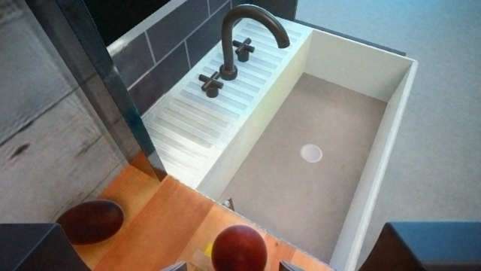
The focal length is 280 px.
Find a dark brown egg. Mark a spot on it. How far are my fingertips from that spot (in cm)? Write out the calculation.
Where the fingertips would meet: pixel (233, 267), depth ≈ 15.1 cm
Dark brown egg: pixel (77, 220), depth ≈ 23.8 cm
Forward = object depth - fingertip depth = 23.8 - 15.1 = 8.7 cm
Right of the fingertips ≈ -13.4 cm
Down from the fingertips ≈ 0.1 cm
Total distance = sqrt(forward^2 + right^2 + down^2) = sqrt(8.7^2 + (-13.4)^2 + 0.1^2) = 16.0 cm
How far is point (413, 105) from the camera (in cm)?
109.1
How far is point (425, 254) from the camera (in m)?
0.043
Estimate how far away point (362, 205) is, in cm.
30.3
